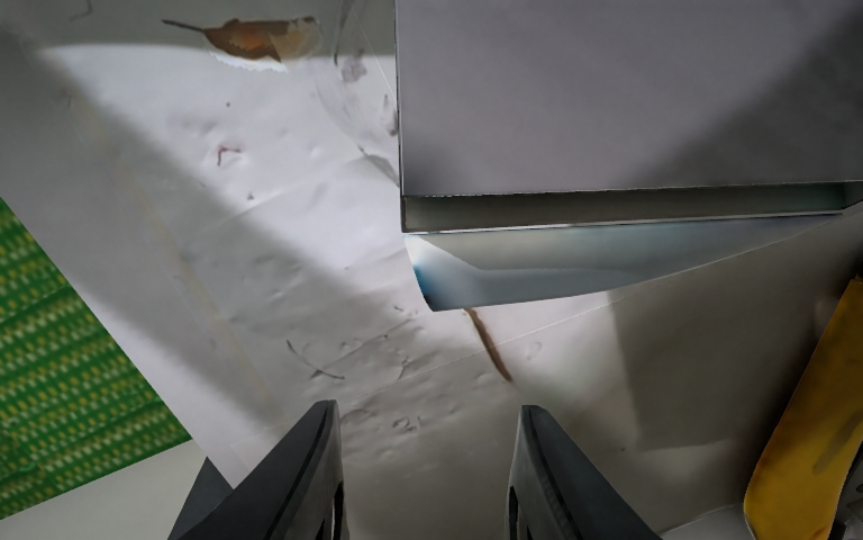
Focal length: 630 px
### Robot, how far forward along the tool axis is the surface at (481, 483) from your fingertips?
The along-axis distance from the fingertips to the surface at (481, 483) works out to 13.1 cm.

### To line the tool tip up with the surface at (47, 91), do you move up or down in the image?
As shown by the wrist cam, the gripper reaches the surface at (47, 91) in aim by moving up.

### The gripper should point straight at the surface at (481, 483). How far must it move in each in-plane direction?
For the TCP to aim directly at the surface at (481, 483), the required in-plane correction is 2.4 cm to the right and 16.2 cm down.

